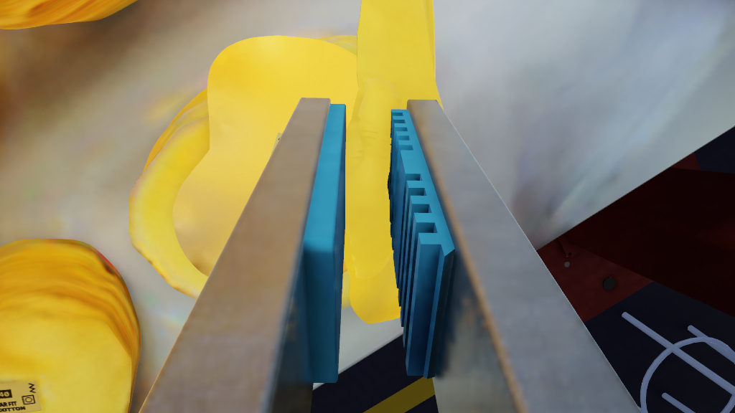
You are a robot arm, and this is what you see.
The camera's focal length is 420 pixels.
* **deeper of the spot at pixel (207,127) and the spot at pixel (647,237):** spot at pixel (647,237)
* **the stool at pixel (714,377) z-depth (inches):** 40.0
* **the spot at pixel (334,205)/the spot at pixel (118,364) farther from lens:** spot at pixel (118,364)
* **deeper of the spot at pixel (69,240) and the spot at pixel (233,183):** spot at pixel (69,240)
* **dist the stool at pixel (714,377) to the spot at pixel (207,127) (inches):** 50.8
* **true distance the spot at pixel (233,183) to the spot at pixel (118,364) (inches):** 7.6
